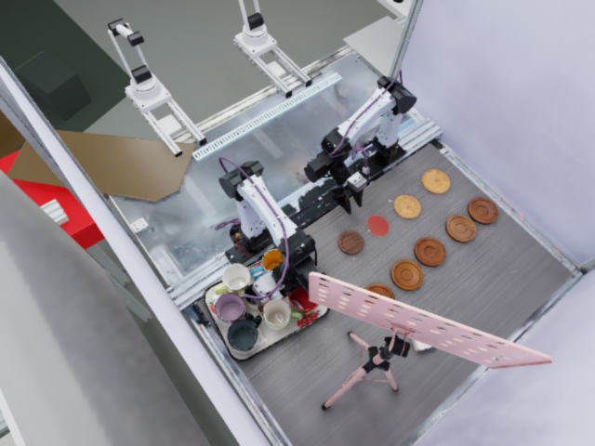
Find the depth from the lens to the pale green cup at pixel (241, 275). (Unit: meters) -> Roughly 1.35 meters
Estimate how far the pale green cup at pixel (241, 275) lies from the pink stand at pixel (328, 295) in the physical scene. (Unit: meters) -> Roughly 0.60 meters
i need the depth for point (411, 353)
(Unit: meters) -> Roughly 1.30 meters
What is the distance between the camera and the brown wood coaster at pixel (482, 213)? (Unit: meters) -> Roughly 1.53 meters
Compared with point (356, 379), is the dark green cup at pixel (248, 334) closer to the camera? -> No
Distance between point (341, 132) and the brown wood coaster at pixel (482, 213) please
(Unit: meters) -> Roughly 0.68 meters
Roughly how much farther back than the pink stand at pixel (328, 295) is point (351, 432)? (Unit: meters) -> Roughly 0.39 meters
